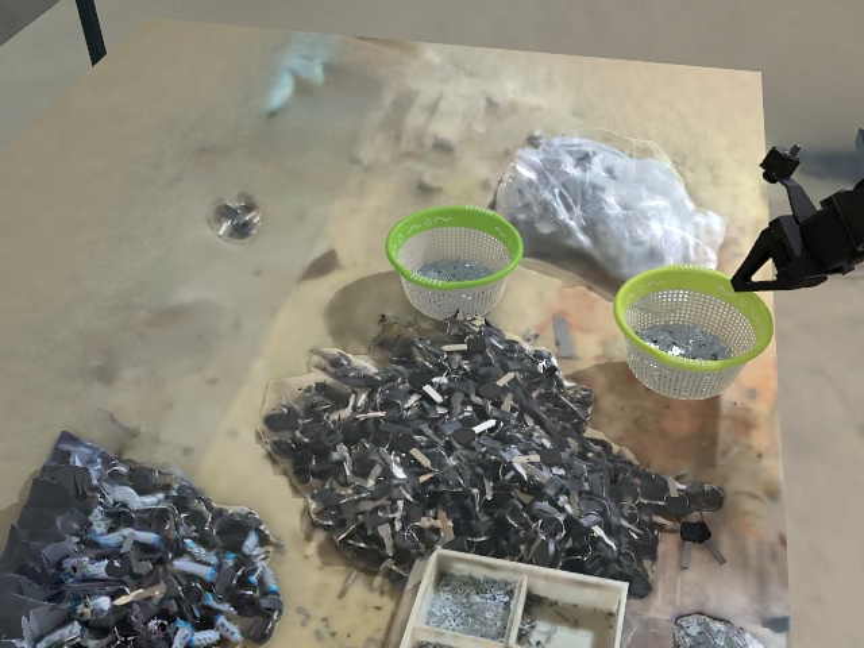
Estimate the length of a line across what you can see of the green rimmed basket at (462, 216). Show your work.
Physical size ≈ 14.6 cm
Edge pixels: (394, 267), (522, 255)
Apparent size = √((522 - 394)² + (267 - 255)²) = 129 px
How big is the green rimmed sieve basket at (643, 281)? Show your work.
Physical size ≈ 15.0 cm
Edge pixels: (633, 277), (739, 375)
Apparent size = √((739 - 633)² + (375 - 277)²) = 144 px
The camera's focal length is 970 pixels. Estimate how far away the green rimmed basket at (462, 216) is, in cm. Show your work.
Distance = focal length · physical size / apparent size = 970 · 14.6 / 129 = 109.8 cm
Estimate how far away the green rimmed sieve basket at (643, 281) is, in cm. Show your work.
Distance = focal length · physical size / apparent size = 970 · 15.0 / 144 = 101.0 cm
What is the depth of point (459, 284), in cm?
106.4
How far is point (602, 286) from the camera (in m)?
1.17
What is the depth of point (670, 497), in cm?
91.6
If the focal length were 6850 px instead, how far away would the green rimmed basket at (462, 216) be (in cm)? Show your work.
Distance = focal length · physical size / apparent size = 6850 · 14.6 / 129 = 775.3 cm
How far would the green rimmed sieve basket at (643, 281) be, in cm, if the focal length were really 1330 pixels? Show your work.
Distance = focal length · physical size / apparent size = 1330 · 15.0 / 144 = 138.5 cm
